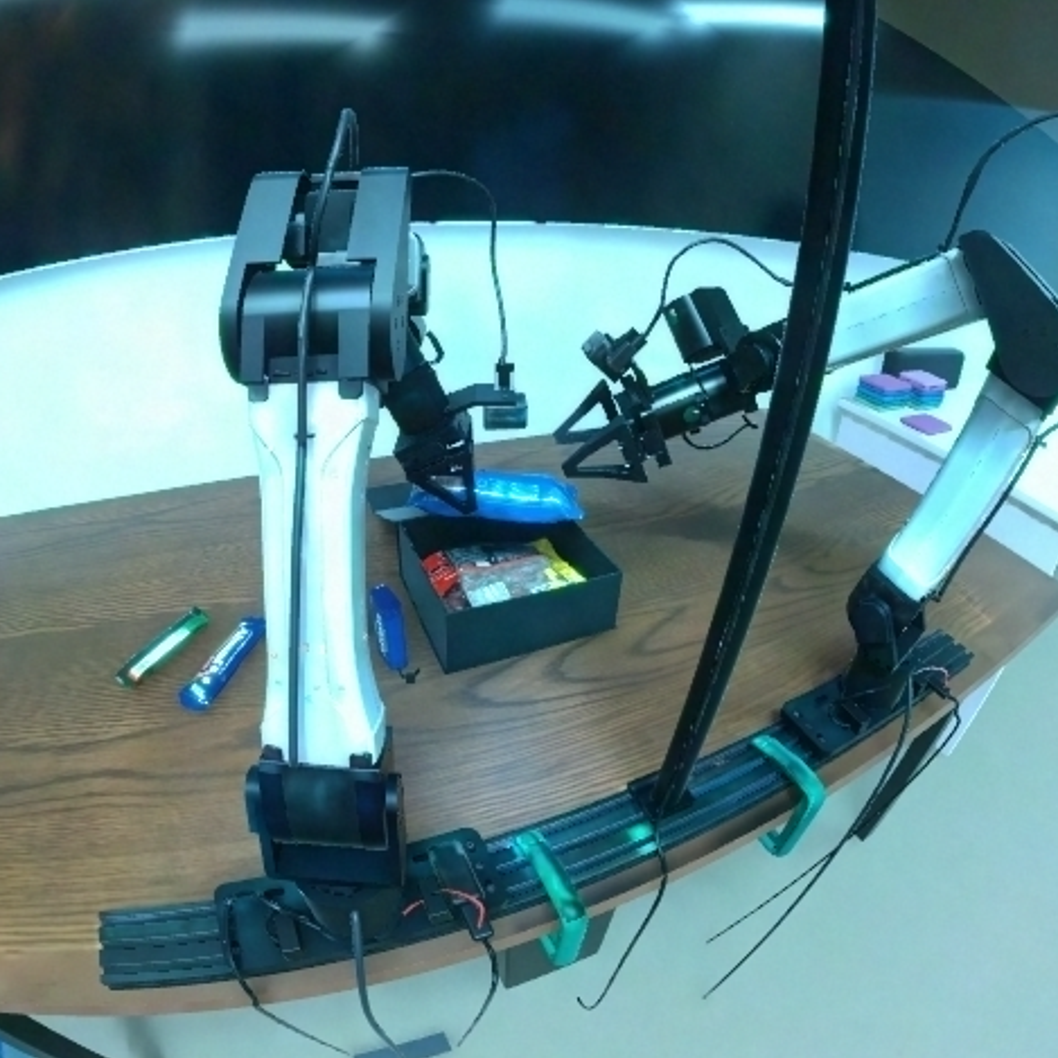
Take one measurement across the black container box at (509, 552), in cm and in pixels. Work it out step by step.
Real size ≈ 21.9 cm
Endpoints: (403, 582), (585, 532)
Size in pixels = √((585 − 403)² + (582 − 532)²) = 189 px
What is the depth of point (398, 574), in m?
0.744
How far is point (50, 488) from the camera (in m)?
0.869
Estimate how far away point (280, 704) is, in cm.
28.3
